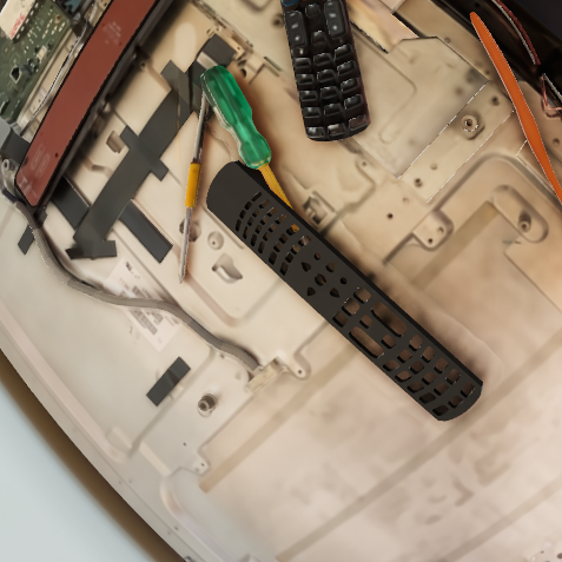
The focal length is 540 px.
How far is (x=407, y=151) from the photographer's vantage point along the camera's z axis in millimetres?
355

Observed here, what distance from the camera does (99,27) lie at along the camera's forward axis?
418 millimetres

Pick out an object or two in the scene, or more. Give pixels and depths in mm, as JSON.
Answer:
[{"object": "yellow-sleeved screwdriver shaft", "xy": [193, 164], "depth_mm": 417}, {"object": "reddish-brown electronic module", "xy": [73, 90], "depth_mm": 440}, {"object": "metal plate", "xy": [250, 8], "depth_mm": 374}]

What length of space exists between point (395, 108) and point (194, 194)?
17.3 centimetres

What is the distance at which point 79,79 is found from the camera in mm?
436

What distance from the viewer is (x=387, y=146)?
0.359m

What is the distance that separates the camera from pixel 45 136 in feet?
1.516

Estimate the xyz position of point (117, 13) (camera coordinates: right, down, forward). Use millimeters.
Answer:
(-147, -226, 409)

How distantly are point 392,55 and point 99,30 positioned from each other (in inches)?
10.20

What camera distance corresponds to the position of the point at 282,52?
0.373m

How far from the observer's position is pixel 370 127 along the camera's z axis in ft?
1.184

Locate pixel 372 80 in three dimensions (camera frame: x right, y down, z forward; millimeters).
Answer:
(63, -140, 353)

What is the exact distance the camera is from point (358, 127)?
359 millimetres
